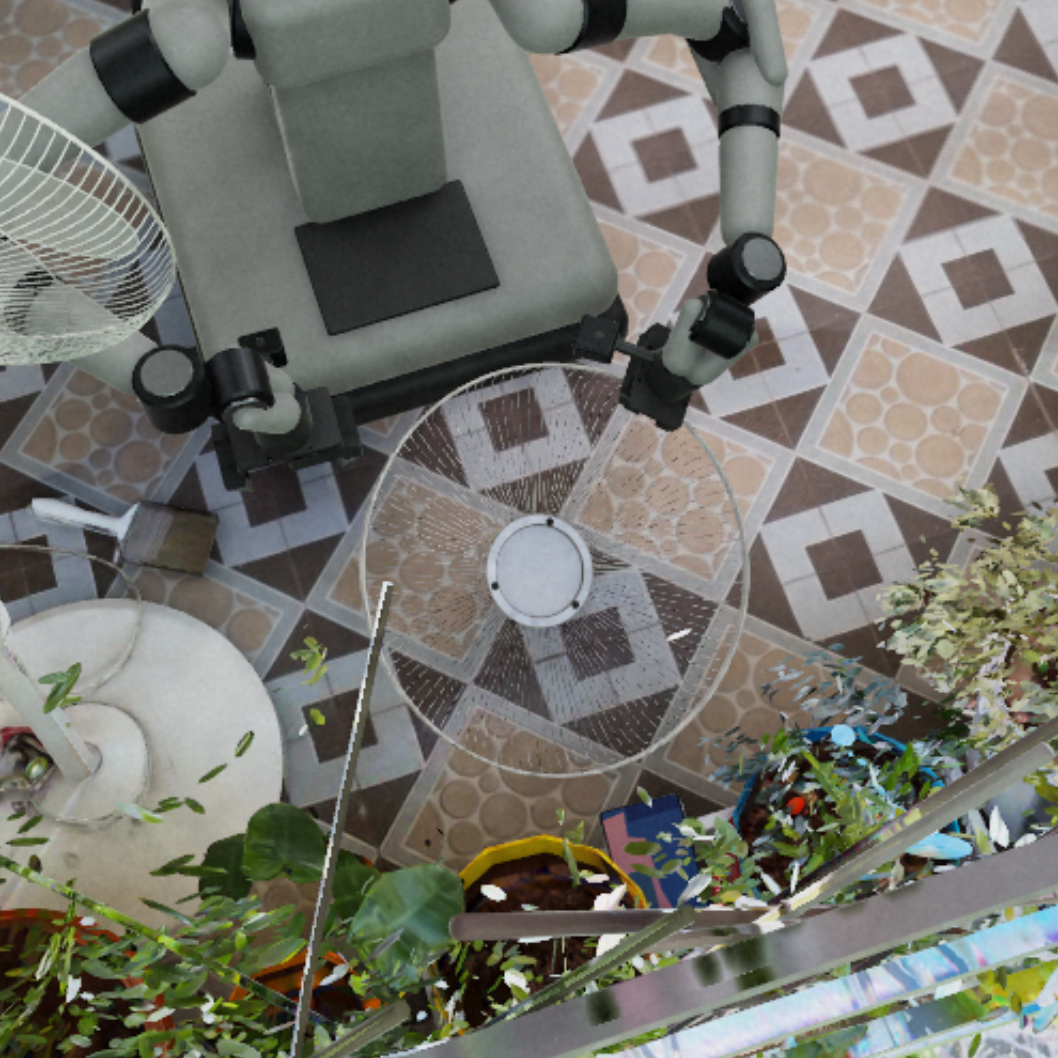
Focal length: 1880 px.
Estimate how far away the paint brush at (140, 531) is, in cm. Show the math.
Actual size ≈ 21.4 cm
Edges: (36, 514), (211, 544)
Size in the image = sqrt((211 - 36)^2 + (544 - 514)^2) = 178 px
Distance = focal length * actual size / size in the image = 1880 * 21.4 / 178 = 226.0 cm
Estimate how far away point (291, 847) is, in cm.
163.7
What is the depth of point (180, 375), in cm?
164.4
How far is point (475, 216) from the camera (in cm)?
213.8
